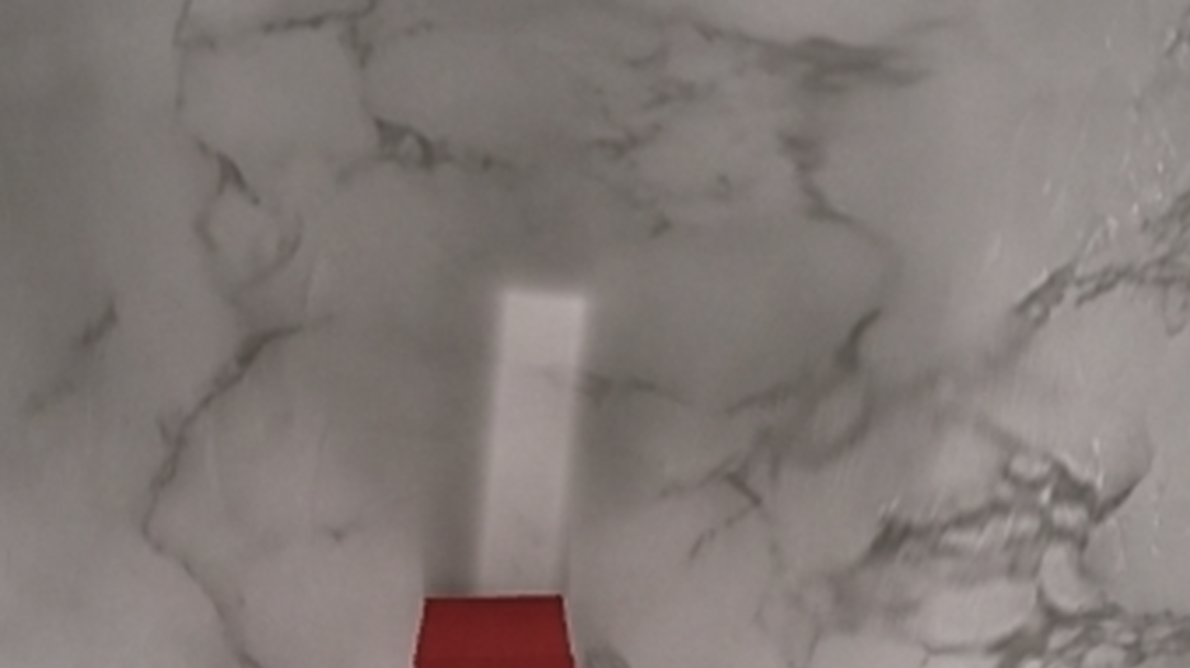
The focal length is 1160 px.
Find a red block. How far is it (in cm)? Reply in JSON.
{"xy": [467, 606], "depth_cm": 25.9}
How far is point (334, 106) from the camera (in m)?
0.24
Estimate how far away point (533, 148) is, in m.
0.24
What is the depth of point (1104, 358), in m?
0.25
